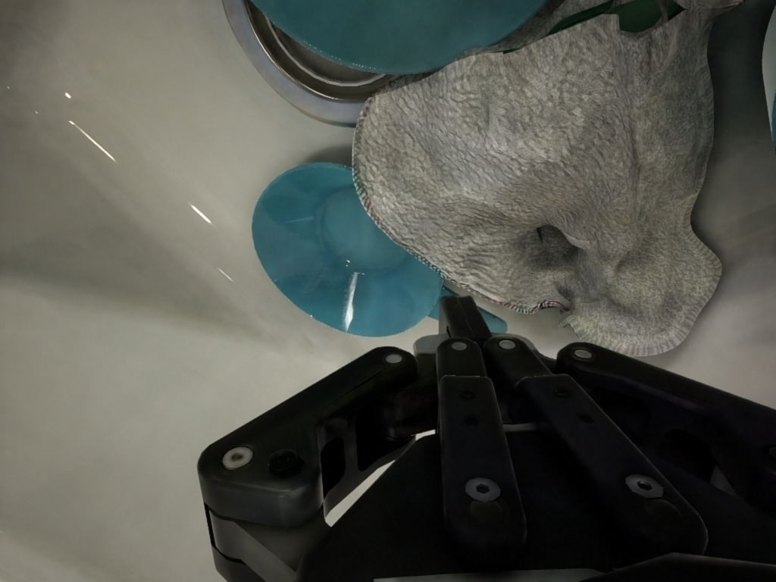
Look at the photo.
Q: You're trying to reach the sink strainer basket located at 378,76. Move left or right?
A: left
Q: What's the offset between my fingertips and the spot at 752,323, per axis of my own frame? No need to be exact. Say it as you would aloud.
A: thirteen centimetres to the right; one centimetre down; two centimetres forward
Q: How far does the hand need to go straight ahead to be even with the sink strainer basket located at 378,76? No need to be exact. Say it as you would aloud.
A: eight centimetres
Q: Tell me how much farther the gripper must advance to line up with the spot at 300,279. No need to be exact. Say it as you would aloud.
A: ten centimetres
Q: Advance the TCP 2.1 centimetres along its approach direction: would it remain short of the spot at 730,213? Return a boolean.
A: true
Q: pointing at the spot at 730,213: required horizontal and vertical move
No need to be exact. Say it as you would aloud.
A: twelve centimetres to the right; three centimetres up
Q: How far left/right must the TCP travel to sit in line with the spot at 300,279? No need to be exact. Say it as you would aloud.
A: seven centimetres to the left
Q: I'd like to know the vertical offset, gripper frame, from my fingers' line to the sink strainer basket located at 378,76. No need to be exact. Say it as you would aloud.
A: nine centimetres up
